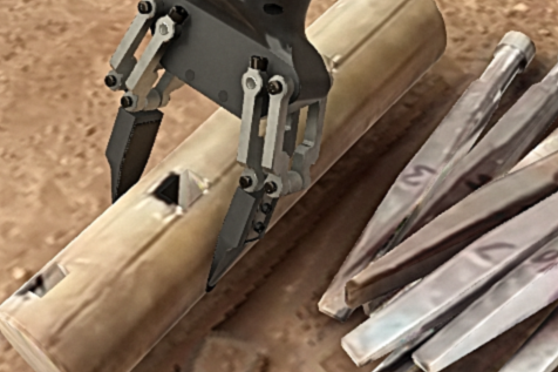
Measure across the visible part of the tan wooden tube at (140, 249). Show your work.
Physical size ~ 6.0 cm
Opposite edges: (105, 210), (192, 306)
Size in pixels = sqrt((192 - 105)**2 + (306 - 210)**2) = 130 px
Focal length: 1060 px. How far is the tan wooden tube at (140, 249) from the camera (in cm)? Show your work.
Distance = focal length * physical size / size in pixels = 1060 * 6.0 / 130 = 48.9 cm
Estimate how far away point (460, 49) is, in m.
0.62
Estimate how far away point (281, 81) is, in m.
0.44
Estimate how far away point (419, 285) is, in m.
0.48
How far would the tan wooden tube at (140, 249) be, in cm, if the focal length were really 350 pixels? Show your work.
Distance = focal length * physical size / size in pixels = 350 * 6.0 / 130 = 16.2 cm
